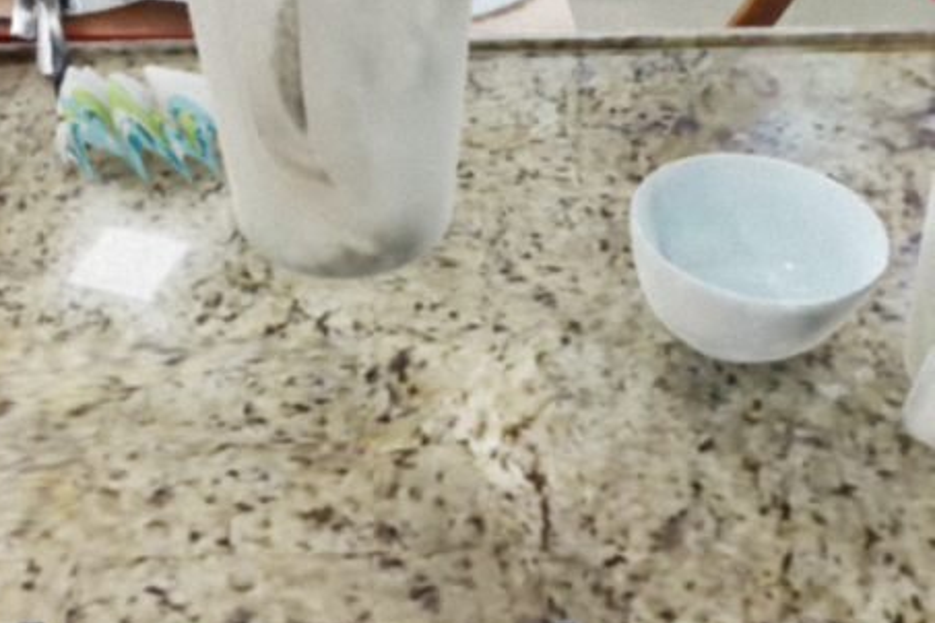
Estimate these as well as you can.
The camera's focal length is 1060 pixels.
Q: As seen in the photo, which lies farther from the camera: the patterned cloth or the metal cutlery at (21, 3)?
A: the metal cutlery
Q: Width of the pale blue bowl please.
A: 12.4 cm
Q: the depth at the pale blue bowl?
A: 59.4 cm
